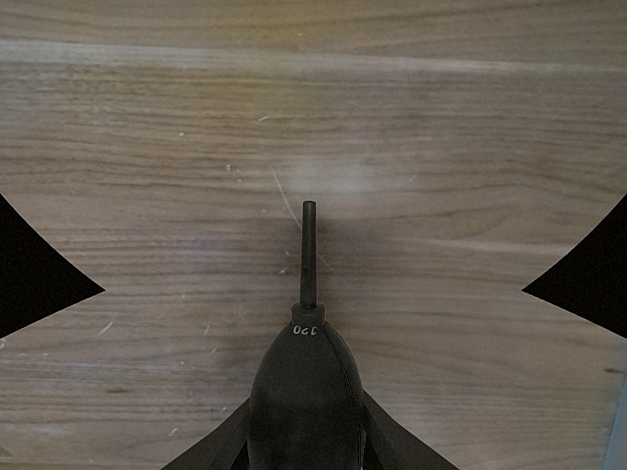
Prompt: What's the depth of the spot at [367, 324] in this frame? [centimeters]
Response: around 13.2 cm

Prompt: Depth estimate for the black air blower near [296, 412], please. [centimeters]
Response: around 6.8 cm

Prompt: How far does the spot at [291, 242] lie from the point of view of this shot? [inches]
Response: around 5.0 in

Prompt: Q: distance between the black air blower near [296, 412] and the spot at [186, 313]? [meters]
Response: around 0.102 m

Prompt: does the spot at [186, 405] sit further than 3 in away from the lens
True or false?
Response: true

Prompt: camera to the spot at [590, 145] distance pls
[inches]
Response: around 4.7 in

